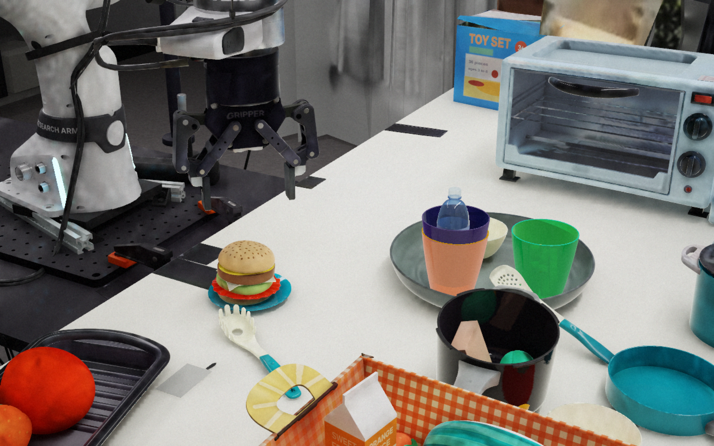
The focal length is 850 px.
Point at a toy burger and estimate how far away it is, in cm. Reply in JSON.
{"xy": [249, 286], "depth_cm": 98.0}
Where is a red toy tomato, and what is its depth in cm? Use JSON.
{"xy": [28, 384], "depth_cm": 74.8}
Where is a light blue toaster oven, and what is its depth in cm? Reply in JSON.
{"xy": [598, 104], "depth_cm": 121.9}
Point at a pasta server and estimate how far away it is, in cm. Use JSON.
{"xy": [252, 346], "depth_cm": 90.6}
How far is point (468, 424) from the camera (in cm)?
64.9
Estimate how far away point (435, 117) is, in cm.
168.0
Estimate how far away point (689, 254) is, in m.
1.12
